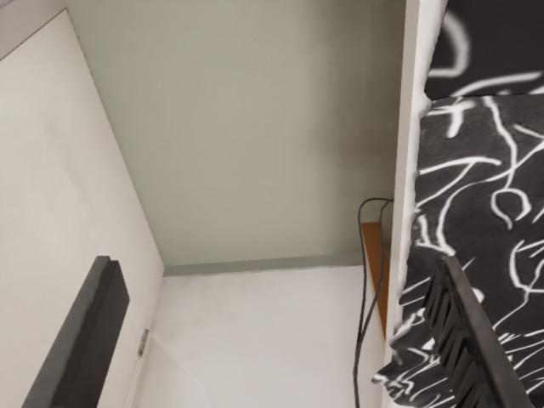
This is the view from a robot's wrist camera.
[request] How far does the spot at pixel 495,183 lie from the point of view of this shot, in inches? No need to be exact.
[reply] 11
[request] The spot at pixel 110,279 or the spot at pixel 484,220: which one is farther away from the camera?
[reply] spot at pixel 484,220
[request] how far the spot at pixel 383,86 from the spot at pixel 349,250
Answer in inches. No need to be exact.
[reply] 22
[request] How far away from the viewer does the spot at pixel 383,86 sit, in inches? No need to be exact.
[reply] 43
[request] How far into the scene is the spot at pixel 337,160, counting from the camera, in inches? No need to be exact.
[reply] 48
